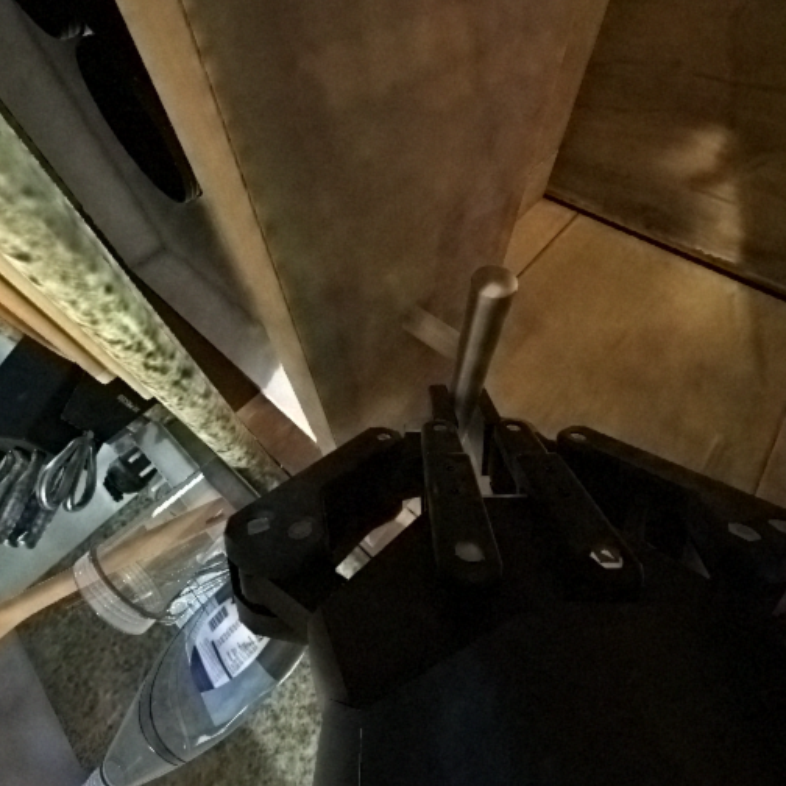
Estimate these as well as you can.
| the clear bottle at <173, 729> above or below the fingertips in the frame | below |
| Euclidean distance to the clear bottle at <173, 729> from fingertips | 17 in |
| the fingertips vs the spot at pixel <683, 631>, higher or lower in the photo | higher |
